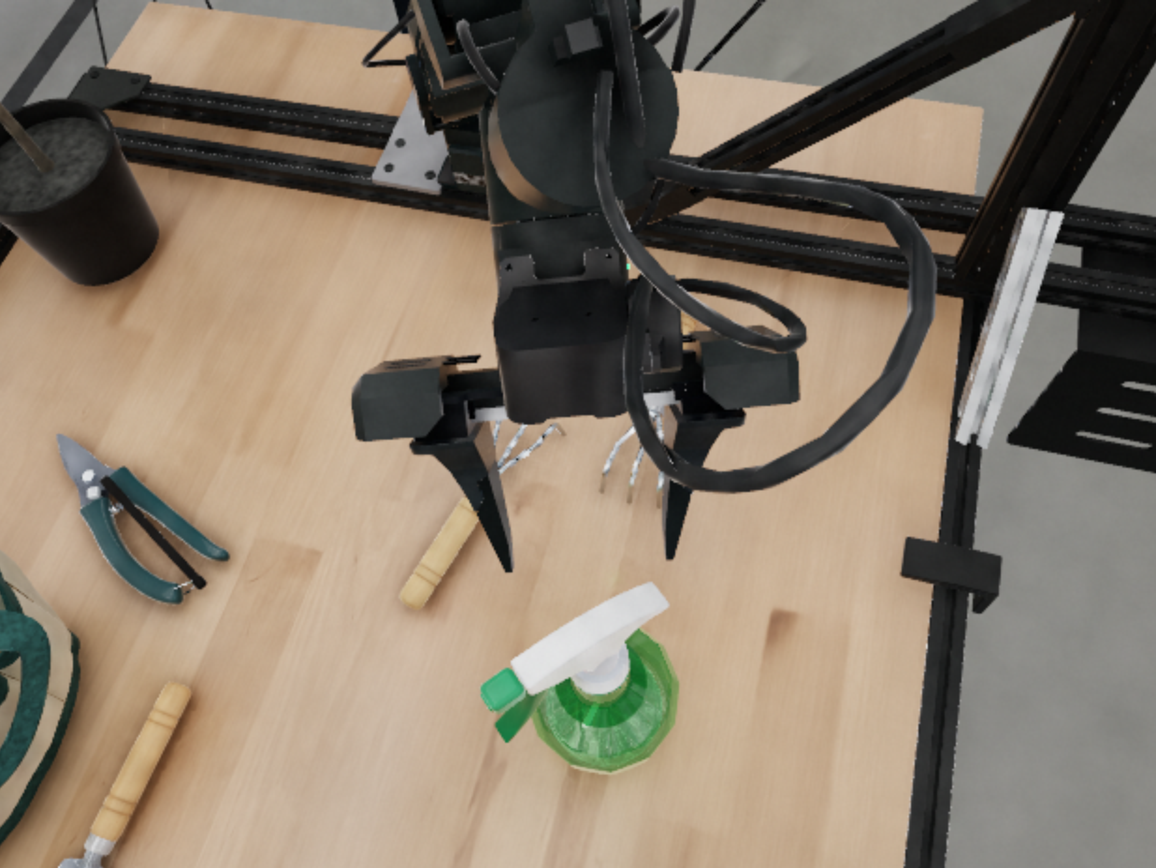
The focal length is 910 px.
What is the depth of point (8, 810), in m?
0.512
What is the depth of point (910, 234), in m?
0.211
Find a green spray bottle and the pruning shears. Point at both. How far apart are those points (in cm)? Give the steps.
Green spray bottle: pixel (608, 709), depth ≈ 45.2 cm
Pruning shears: pixel (101, 485), depth ≈ 61.4 cm
Difference across the image ≈ 34.6 cm
Depth difference = 61.4 - 45.2 = 16.2 cm
Total distance = sqrt(difference across the image^2 + depth difference^2) = sqrt(34.6^2 + 16.2^2) = 38.2 cm
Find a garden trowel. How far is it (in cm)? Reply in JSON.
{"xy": [128, 788], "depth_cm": 51.5}
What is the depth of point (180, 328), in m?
0.681
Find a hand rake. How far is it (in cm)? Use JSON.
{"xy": [419, 593], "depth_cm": 55.1}
